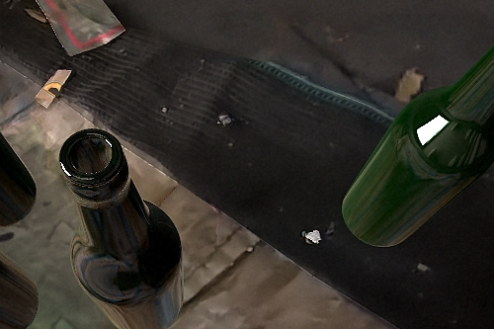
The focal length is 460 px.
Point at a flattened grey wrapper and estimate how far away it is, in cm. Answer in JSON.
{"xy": [70, 12], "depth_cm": 53.4}
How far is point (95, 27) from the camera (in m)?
0.528
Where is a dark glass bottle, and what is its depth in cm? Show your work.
Position in the image: (123, 274)
Opposite edges: (72, 237), (175, 225)
Span in the image = √((175 − 72)² + (237 − 225)²) = 104 px
True span ≈ 6.3 cm
Depth = focal length × true span / span in the image = 460 × 6.3 / 104 = 27.9 cm
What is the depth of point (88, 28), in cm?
52.7
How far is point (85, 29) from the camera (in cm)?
52.7
